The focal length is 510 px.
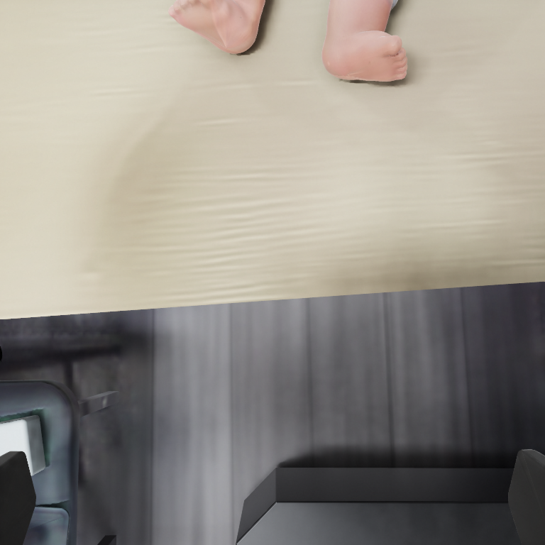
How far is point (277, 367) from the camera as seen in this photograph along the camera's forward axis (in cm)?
104.8

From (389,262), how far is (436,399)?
791 millimetres

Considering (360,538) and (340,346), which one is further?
(340,346)

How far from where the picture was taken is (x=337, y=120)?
1.152ft

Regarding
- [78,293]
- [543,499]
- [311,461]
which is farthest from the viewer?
[311,461]

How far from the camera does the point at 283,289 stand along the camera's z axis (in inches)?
13.23

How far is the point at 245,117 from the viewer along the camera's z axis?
352 millimetres

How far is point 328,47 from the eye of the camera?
1.079 ft

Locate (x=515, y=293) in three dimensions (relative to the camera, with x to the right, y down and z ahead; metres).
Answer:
(0.510, 0.044, 1.065)

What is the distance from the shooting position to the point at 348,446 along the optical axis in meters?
1.027

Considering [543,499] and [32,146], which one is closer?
[543,499]

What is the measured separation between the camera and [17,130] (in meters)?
0.351

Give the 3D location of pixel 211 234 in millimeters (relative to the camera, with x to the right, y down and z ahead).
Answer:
(-41, -26, 341)

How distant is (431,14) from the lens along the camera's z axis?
361 mm

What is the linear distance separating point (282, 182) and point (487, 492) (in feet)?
2.393

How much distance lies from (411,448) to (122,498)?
0.589 metres

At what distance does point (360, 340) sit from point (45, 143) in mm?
814
